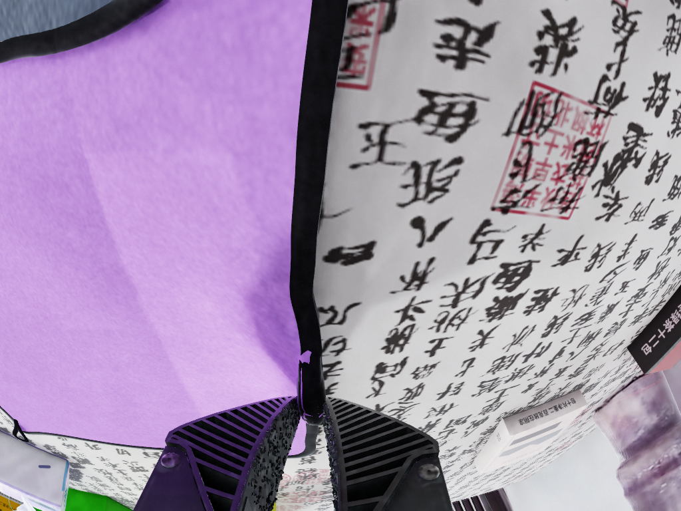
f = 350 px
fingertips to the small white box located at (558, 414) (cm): 21 to the right / 13 down / 11 forward
